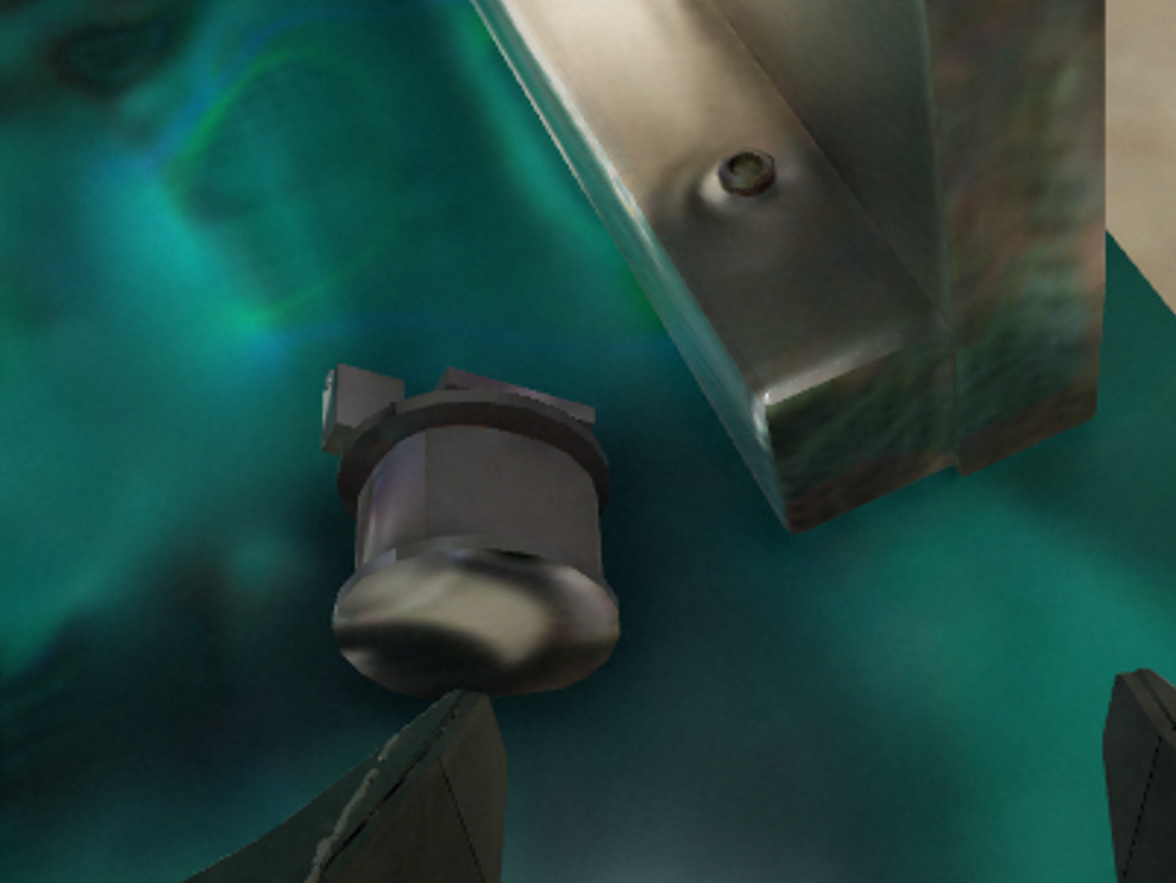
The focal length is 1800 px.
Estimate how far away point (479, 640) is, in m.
0.213
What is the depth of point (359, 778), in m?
0.123
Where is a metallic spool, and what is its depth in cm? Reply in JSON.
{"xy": [429, 511], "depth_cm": 20.3}
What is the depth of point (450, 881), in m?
0.133
